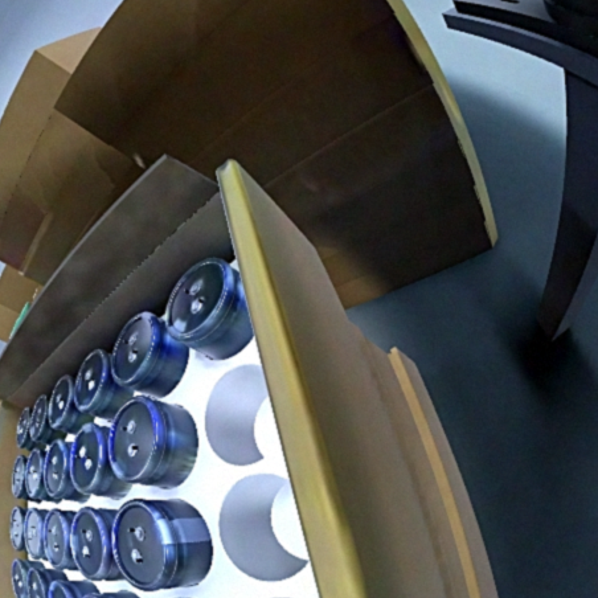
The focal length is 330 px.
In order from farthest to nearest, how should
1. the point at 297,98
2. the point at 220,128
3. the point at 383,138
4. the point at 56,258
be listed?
the point at 56,258 → the point at 383,138 → the point at 220,128 → the point at 297,98

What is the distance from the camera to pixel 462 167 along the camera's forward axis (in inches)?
13.29

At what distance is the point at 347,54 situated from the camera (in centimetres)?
22.6

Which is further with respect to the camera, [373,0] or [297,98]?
[297,98]

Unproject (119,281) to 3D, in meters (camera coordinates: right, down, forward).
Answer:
(-0.088, -0.008, 0.143)

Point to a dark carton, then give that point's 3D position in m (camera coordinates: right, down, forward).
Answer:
[463,132], at (0.194, -0.182, 0.306)

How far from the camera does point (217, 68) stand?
22.7 centimetres

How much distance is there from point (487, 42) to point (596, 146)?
884 mm

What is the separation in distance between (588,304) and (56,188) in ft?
2.827

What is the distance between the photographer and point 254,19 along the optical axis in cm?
19.2

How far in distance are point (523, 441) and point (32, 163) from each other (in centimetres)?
84.7

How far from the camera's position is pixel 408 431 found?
267 millimetres

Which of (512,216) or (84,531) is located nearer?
(84,531)

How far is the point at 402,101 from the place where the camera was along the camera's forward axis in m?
0.267

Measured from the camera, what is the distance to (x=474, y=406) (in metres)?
0.405

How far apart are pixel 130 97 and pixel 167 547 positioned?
1.101 feet

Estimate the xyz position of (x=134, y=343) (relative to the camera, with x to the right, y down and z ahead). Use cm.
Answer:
(-7.7, 2.2, 13.9)

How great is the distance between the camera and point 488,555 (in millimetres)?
290
